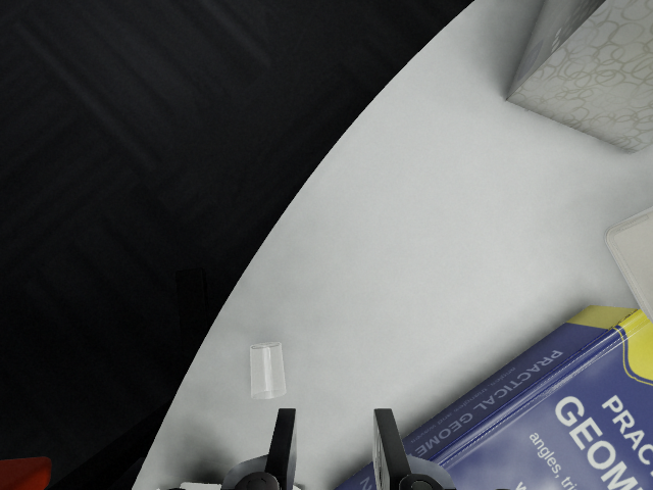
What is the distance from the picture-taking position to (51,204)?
100.7 cm

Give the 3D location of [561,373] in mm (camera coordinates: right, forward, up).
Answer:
(149, 231, -81)

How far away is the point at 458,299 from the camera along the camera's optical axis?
0.278m

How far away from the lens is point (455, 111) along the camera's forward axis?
295mm

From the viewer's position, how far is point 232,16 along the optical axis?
108.0 centimetres

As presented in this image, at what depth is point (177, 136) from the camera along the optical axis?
1035 millimetres

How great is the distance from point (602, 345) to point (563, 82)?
0.587 ft

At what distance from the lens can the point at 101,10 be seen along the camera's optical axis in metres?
1.076

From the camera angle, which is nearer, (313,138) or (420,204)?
(420,204)

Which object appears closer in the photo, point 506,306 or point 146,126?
point 506,306

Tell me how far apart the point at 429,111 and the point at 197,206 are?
843mm

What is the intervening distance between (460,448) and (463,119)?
0.783ft

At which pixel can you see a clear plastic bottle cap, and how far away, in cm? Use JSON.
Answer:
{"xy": [262, 366], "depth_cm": 24.7}

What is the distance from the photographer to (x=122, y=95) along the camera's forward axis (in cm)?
104.7

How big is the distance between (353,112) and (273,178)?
29.8 centimetres

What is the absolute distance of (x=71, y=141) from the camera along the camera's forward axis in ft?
3.376

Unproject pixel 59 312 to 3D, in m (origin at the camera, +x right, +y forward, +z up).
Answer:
(-0.712, 0.974, -0.181)

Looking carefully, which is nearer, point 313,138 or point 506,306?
point 506,306
